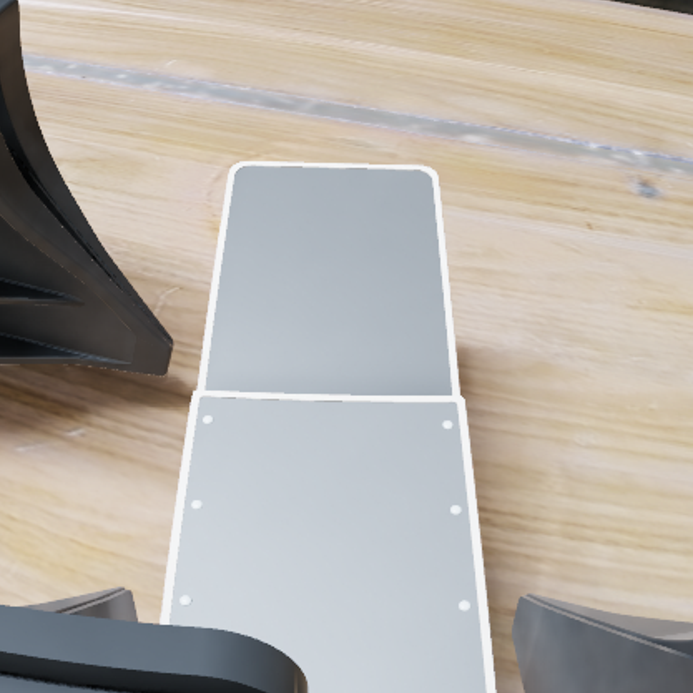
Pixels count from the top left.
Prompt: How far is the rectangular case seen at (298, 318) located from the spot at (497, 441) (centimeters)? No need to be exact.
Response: 9

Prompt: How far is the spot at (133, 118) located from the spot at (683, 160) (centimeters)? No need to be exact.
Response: 29

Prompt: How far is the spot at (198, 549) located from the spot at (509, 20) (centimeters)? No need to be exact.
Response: 49

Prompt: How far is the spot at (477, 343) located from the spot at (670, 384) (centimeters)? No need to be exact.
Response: 7

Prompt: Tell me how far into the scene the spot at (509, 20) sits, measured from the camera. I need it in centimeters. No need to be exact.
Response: 54

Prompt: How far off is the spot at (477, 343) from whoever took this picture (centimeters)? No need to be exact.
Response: 30

